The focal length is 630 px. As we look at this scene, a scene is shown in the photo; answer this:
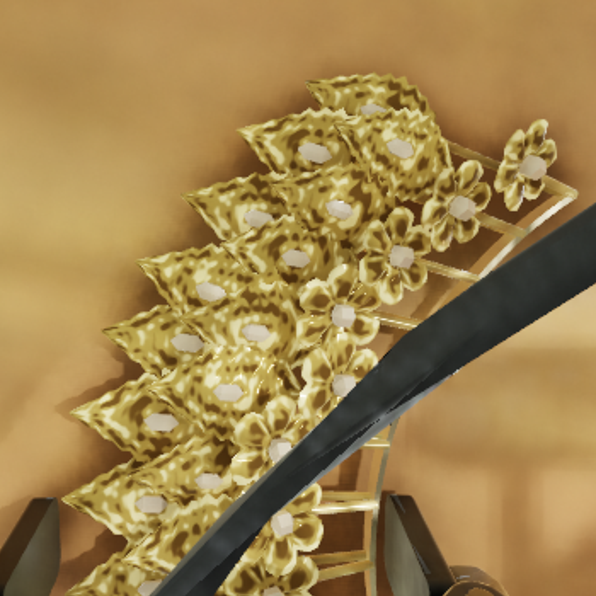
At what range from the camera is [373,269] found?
0.459 feet

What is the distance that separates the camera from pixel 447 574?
138mm

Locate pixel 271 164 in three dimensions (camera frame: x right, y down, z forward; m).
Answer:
(-0.007, -0.033, 0.148)

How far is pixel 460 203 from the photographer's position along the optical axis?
140 millimetres

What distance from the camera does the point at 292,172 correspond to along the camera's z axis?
0.485ft

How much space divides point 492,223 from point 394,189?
24mm

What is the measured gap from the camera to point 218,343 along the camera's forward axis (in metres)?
0.148

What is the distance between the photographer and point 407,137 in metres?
0.146

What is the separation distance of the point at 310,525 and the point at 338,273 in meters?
0.061

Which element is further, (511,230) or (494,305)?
(511,230)

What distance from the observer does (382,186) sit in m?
0.148

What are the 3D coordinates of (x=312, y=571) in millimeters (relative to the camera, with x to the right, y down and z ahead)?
(3, 63, 156)

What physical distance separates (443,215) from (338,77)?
41 mm

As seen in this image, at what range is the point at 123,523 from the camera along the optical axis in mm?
160

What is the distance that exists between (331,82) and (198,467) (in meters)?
0.096

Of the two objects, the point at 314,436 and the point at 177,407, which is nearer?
the point at 314,436
